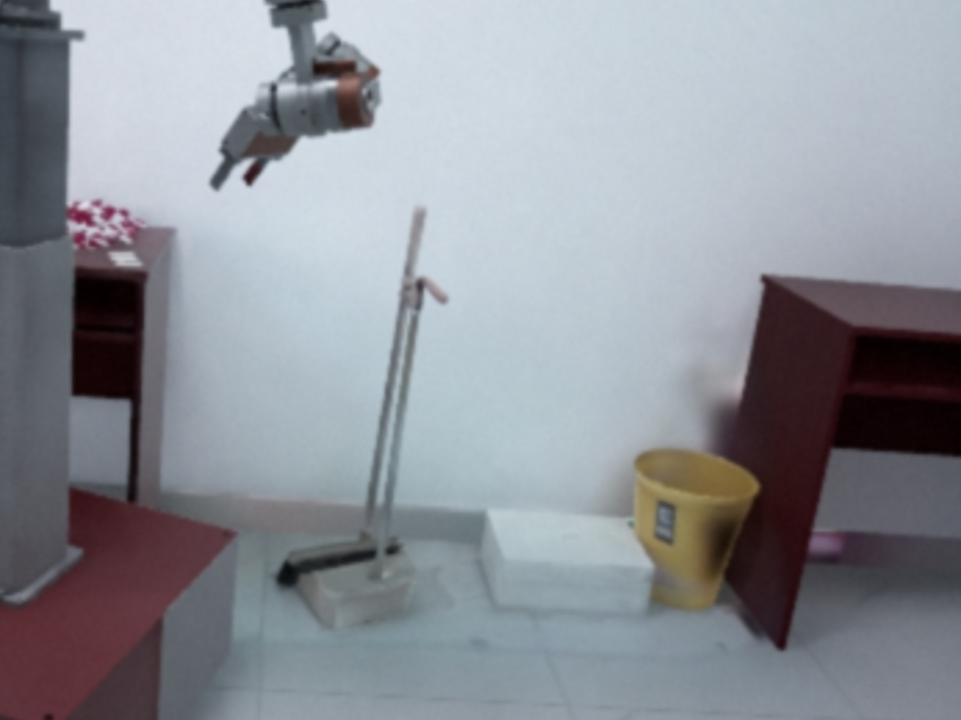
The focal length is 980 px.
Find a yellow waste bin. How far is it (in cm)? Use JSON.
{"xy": [685, 513], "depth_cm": 218.4}
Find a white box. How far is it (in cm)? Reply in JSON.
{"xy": [580, 591], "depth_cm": 218.6}
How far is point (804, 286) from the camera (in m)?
2.24
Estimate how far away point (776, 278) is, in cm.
230.3
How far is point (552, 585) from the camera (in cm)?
218.0
